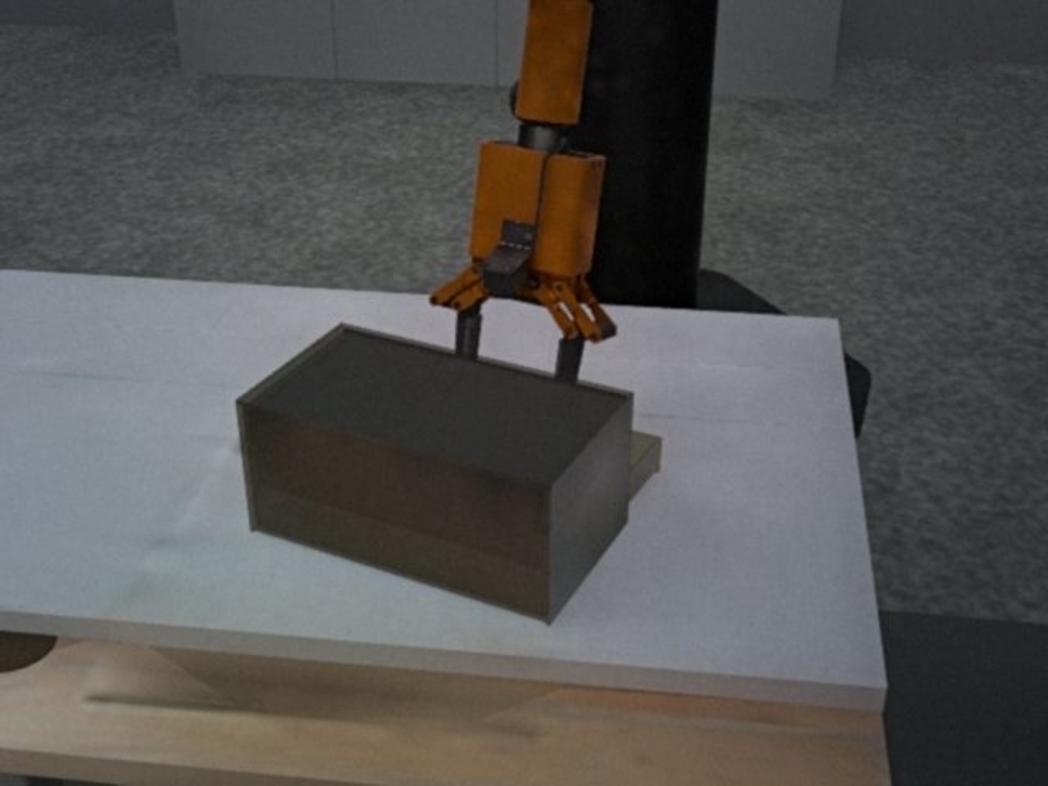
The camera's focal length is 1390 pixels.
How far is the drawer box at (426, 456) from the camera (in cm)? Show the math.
True size: about 27.3 cm
Opposite edges: (239, 397), (628, 521)
Size in the image = sqrt((628 - 239)^2 + (521 - 397)^2) = 408 px
Distance from the camera = focal length * true size / size in the image = 1390 * 27.3 / 408 = 93.0 cm
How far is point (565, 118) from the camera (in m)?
0.947
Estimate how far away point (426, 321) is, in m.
1.240
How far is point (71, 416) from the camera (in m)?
1.094
